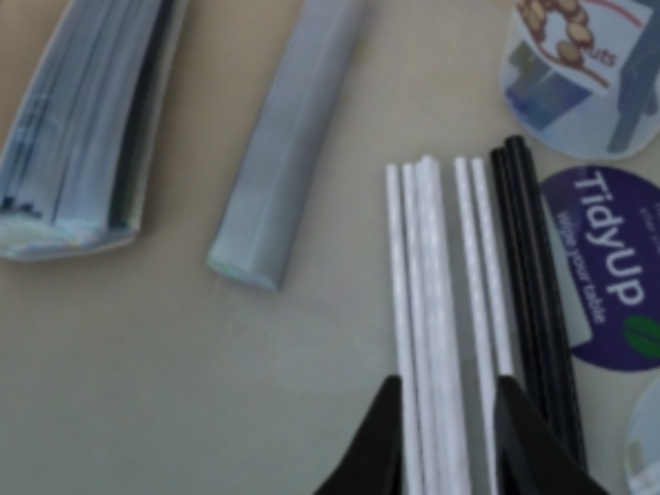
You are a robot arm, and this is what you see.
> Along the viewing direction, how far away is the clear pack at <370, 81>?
The z-distance from the camera to the clear pack at <370, 81> is 0.299 metres.
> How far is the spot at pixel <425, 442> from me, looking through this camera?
The distance from the camera to the spot at pixel <425, 442> is 0.207 metres.
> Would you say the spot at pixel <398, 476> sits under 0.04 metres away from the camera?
no
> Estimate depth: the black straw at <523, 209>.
In camera coordinates, the black straw at <523, 209> has a depth of 0.237 metres.
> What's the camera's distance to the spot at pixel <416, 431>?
Relative to the camera, the spot at pixel <416, 431> sits at a depth of 0.210 metres.
